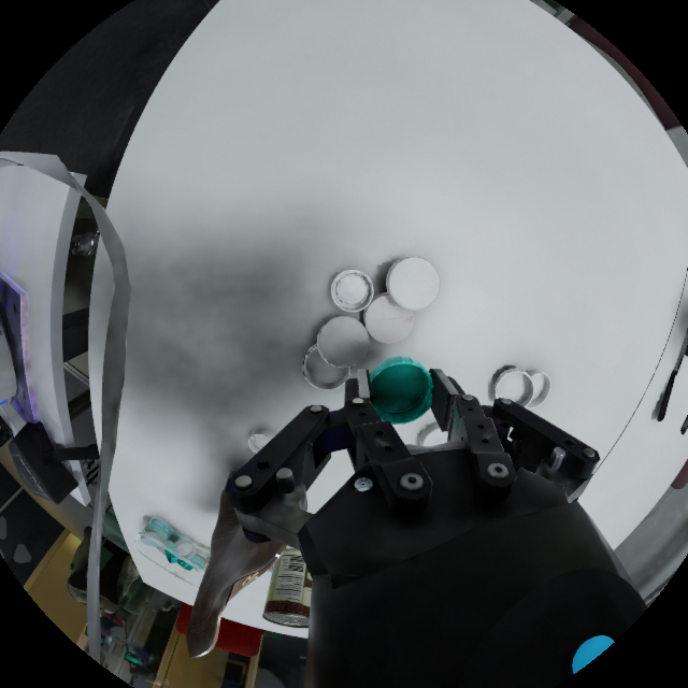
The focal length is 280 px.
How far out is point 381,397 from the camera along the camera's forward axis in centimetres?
16.6

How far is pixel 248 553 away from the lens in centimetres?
15.7

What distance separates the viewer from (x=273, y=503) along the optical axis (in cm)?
7.4

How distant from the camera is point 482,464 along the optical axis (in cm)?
6.8

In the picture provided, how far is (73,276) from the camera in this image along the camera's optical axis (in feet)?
1.546

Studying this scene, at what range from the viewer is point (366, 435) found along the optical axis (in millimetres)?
89

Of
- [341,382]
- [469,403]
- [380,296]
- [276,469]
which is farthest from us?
[341,382]

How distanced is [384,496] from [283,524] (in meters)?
0.030

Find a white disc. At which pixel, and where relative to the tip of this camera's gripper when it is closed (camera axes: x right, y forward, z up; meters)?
(420, 291), offset (0.022, 0.025, 0.062)

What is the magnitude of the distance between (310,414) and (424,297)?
0.125m

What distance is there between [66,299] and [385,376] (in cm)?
87.4

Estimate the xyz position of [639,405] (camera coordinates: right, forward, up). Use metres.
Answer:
(0.466, 0.251, -0.098)

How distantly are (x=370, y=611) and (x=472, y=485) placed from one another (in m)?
0.054

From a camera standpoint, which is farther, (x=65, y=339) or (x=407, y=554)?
(x=65, y=339)

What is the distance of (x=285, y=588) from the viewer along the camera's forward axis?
25.7 cm

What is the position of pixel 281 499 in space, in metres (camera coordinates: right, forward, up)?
(-0.020, 0.076, -0.048)

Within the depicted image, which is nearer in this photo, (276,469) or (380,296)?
(276,469)

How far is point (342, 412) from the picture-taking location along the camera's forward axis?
0.403 ft
